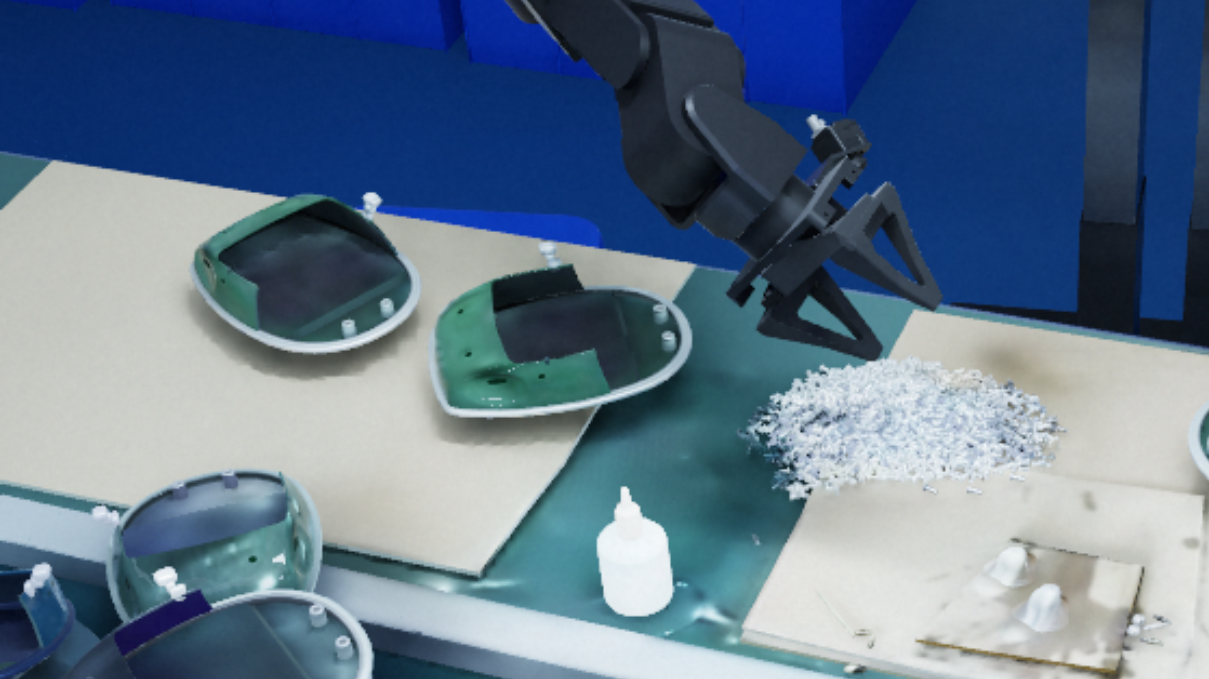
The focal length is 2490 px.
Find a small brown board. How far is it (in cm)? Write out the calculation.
Position in the image: (1091, 623)
Endpoints: (962, 589), (1130, 620)
Apparent size = sqrt((1130 - 962)**2 + (620 - 589)**2) = 171 px
Physical size ~ 10.9 cm
Distance = focal length * physical size / apparent size = 2490 * 10.9 / 171 = 158.7 cm
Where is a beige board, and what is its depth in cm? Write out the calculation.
Position in the image: (913, 546)
Endpoints: (796, 524), (1193, 615)
Apparent size = sqrt((1193 - 796)**2 + (615 - 524)**2) = 407 px
Physical size ~ 27.1 cm
Distance = focal length * physical size / apparent size = 2490 * 27.1 / 407 = 165.8 cm
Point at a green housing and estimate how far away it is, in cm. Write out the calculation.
Position in the image: (256, 262)
Endpoints: (227, 321), (388, 238)
Apparent size = sqrt((388 - 227)**2 + (321 - 238)**2) = 181 px
Physical size ~ 14.1 cm
Distance = focal length * physical size / apparent size = 2490 * 14.1 / 181 = 194.0 cm
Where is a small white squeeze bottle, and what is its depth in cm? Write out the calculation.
Position in the image: (643, 571)
Endpoints: (601, 571), (670, 564)
Apparent size = sqrt((670 - 601)**2 + (571 - 564)**2) = 69 px
Physical size ~ 4.5 cm
Distance = focal length * physical size / apparent size = 2490 * 4.5 / 69 = 162.4 cm
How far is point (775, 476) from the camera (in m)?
1.724
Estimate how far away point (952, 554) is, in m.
1.645
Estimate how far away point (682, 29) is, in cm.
154.2
